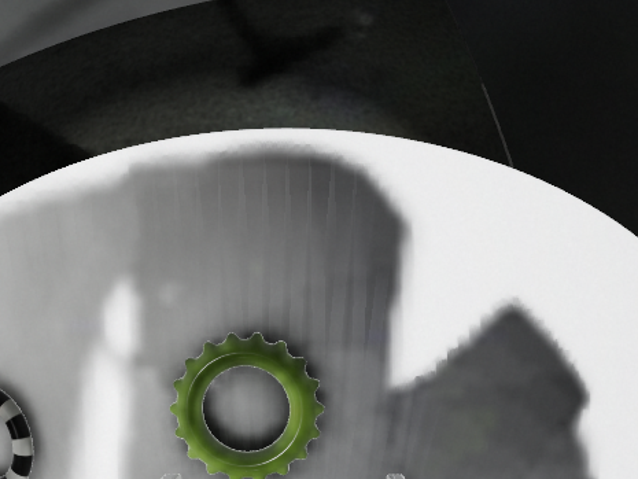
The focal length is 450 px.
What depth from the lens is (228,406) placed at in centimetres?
18.1

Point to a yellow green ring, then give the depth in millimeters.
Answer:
(305,413), 171 millimeters

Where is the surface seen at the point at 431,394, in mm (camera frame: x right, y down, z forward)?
(52, 69, 188)

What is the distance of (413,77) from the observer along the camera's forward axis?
1.46 m

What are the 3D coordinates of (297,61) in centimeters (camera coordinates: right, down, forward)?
(-6.8, -61.0, 143.9)

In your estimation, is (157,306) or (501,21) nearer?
(157,306)

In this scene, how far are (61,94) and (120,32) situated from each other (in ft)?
1.04

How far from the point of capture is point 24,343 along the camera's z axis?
17.9 centimetres

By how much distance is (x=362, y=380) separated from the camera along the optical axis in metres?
0.19

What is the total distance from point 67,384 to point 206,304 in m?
0.08

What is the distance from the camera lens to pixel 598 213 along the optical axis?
0.22 meters

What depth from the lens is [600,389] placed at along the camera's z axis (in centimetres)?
19.4

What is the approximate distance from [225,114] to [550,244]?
1.30 metres

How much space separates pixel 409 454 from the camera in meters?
0.18

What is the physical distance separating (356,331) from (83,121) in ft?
4.87

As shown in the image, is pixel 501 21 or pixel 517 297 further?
pixel 501 21

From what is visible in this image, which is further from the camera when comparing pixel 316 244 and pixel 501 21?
pixel 501 21

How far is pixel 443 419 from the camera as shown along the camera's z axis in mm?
186
